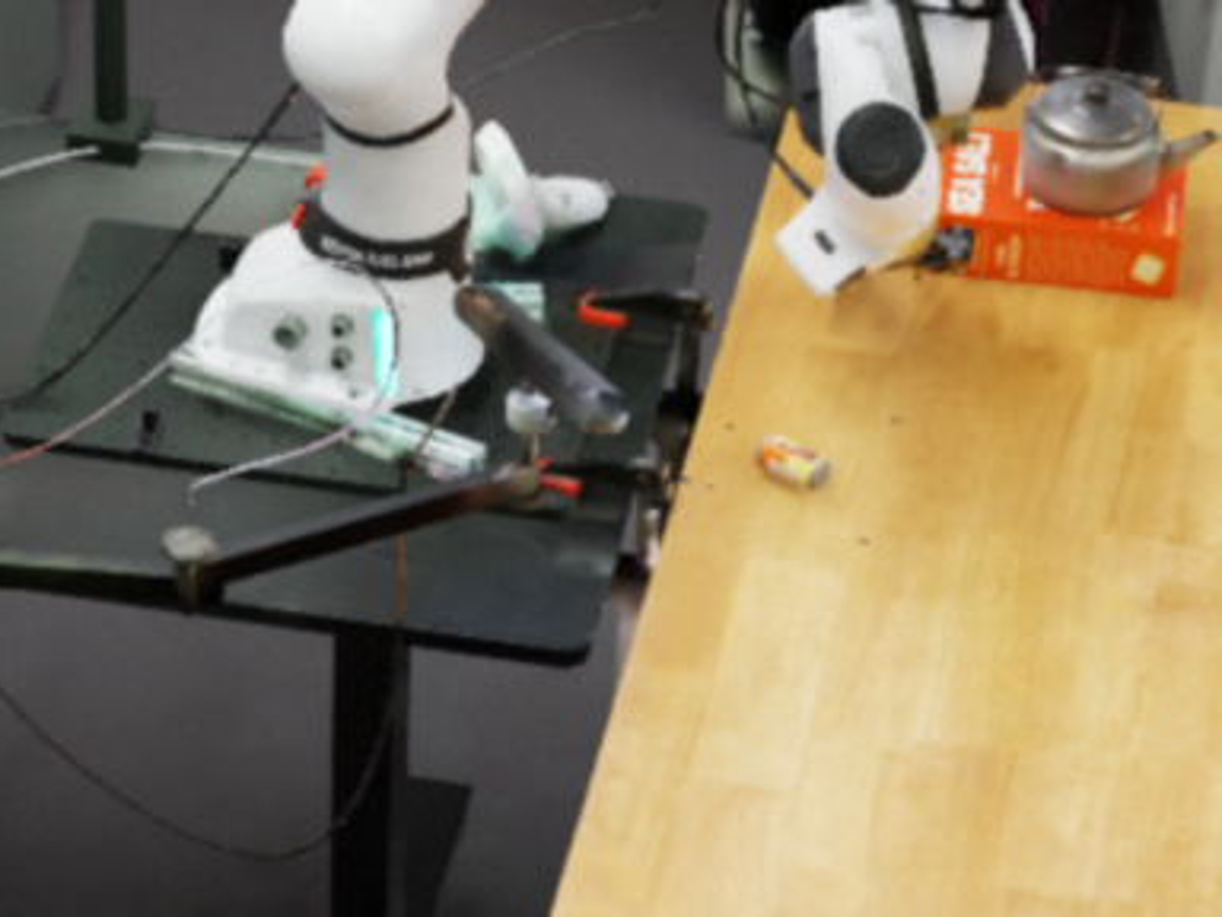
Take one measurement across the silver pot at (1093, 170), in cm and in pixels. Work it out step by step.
Actual size ≈ 14.3 cm
Opposite edges: (1021, 137), (1199, 155)
Apparent size = √((1199 - 1021)² + (155 - 137)²) = 179 px
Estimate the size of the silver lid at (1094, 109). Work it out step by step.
Actual size ≈ 9.4 cm
Opposite edges: (1035, 109), (1151, 109)
Apparent size = 1151 - 1035 = 116 px
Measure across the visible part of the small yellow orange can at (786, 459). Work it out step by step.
Actual size ≈ 5.9 cm
Opposite edges: (757, 446), (827, 478)
Apparent size = √((827 - 757)² + (478 - 446)²) = 77 px
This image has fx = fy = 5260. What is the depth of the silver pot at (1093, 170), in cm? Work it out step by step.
Depth = focal length · actual size / apparent size = 5260 · 14.3 / 179 = 420.2 cm
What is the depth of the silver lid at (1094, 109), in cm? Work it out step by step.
Depth = focal length · actual size / apparent size = 5260 · 9.4 / 116 = 426.2 cm
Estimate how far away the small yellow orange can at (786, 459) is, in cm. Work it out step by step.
Depth = focal length · actual size / apparent size = 5260 · 5.9 / 77 = 403.0 cm
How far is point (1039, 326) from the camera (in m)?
4.228
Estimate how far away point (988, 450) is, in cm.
409.4
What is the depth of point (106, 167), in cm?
439.0
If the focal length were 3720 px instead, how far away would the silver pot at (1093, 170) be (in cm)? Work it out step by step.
Depth = focal length · actual size / apparent size = 3720 · 14.3 / 179 = 297.2 cm
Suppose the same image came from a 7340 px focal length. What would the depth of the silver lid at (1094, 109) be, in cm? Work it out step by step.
Depth = focal length · actual size / apparent size = 7340 · 9.4 / 116 = 594.8 cm
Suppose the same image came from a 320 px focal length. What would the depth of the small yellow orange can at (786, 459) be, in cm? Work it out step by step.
Depth = focal length · actual size / apparent size = 320 · 5.9 / 77 = 24.5 cm
